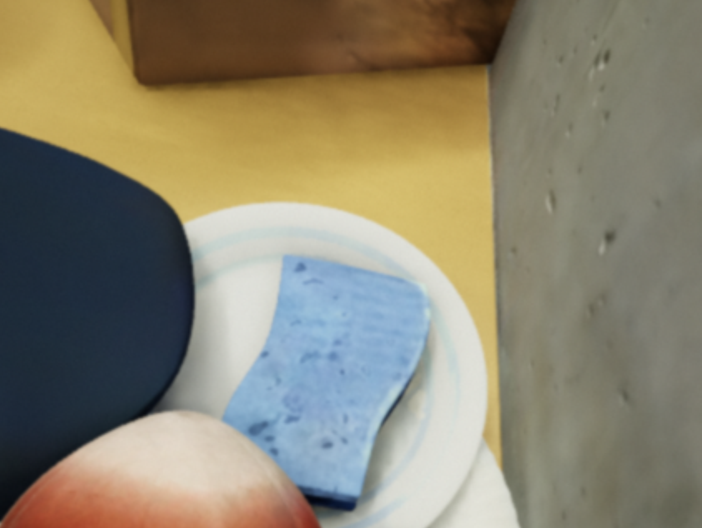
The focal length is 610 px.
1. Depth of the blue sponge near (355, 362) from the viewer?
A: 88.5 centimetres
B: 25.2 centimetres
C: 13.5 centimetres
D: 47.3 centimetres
B
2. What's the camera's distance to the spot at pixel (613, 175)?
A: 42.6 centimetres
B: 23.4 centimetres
B
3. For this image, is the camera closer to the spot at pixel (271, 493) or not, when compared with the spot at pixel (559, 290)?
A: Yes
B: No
A
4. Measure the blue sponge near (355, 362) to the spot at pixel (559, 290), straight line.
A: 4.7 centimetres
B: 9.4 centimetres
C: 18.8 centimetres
B
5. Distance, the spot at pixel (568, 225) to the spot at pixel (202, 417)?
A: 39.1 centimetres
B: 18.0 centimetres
B
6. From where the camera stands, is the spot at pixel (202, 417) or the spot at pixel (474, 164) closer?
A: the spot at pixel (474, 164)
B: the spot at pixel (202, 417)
B
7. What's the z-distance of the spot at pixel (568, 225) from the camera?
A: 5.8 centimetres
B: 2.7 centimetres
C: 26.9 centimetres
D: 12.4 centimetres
C
